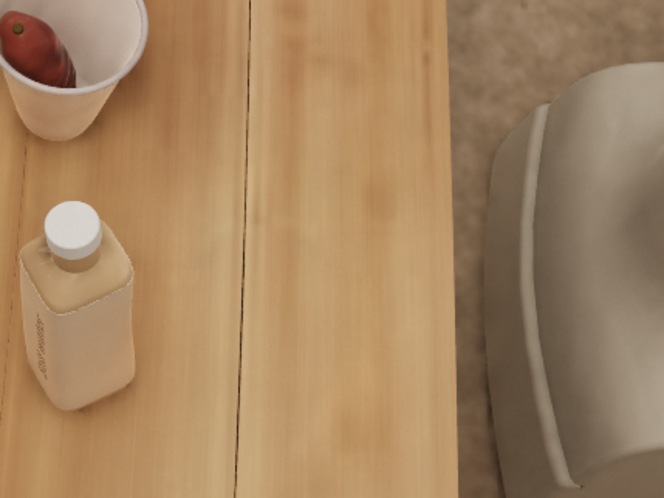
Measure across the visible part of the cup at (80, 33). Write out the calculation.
Physical size ≈ 10.2 cm
Edges: (3, 69), (145, 5)
Size in the image = sqrt((145 - 3)^2 + (69 - 5)^2) = 156 px
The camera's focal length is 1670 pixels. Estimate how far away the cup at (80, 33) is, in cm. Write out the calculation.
Depth = focal length * physical size / size in the image = 1670 * 10.2 / 156 = 109.2 cm
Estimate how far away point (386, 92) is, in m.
1.215
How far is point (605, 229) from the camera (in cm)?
139.5
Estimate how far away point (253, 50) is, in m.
1.213
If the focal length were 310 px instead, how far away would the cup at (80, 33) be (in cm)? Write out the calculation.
Depth = focal length * physical size / size in the image = 310 * 10.2 / 156 = 20.3 cm
